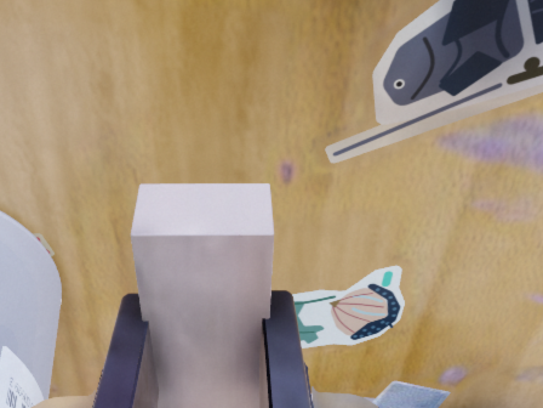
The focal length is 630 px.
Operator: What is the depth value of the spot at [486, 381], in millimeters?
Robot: 291
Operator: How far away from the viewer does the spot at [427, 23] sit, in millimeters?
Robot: 180
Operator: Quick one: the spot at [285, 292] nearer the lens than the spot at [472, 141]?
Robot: yep
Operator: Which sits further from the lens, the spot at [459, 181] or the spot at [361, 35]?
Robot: spot at [459, 181]
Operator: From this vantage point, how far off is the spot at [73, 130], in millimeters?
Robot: 192
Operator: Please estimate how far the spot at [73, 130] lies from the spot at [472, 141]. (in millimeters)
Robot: 127
